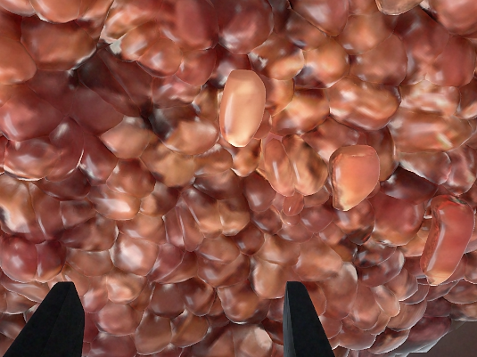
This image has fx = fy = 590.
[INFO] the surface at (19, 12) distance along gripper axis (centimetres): 12.2
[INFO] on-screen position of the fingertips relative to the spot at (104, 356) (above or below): above
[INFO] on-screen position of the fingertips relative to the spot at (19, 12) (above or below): below
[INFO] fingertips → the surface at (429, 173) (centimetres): 17.9
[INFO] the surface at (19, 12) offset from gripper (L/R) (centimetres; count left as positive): +6.8
